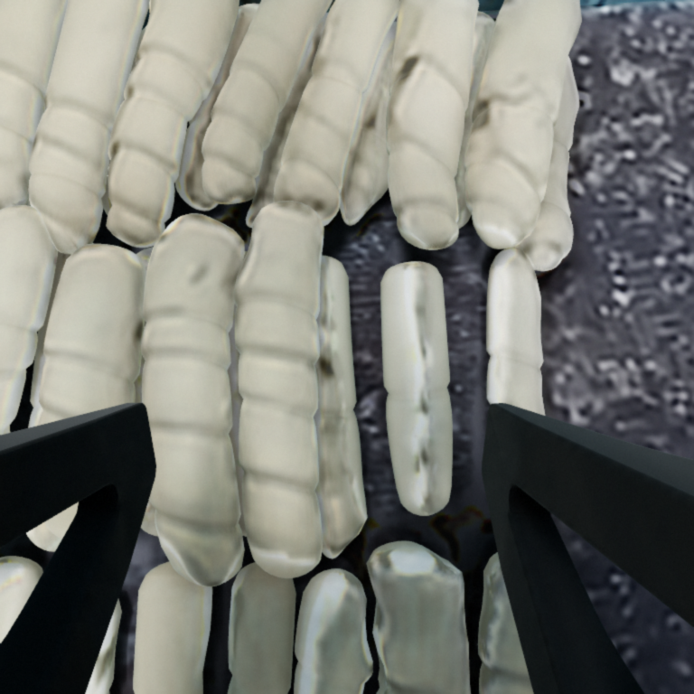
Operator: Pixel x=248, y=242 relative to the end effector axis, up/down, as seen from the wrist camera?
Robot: 1.1 cm up.
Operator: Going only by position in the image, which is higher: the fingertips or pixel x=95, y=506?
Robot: The fingertips.
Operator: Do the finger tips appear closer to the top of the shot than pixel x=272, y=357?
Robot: No.
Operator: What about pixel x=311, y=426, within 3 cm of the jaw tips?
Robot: No.
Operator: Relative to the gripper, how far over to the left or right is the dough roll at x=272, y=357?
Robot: 1.4 cm to the left.
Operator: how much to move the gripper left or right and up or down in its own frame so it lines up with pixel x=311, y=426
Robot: 0.4 cm to the left, then 2.2 cm down.
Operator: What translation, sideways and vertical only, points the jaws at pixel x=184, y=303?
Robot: 3.6 cm to the left, then 0.7 cm up.
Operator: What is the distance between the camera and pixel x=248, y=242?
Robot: Approx. 18.0 cm.
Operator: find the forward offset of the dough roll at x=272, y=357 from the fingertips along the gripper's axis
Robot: Approx. 4.4 cm.
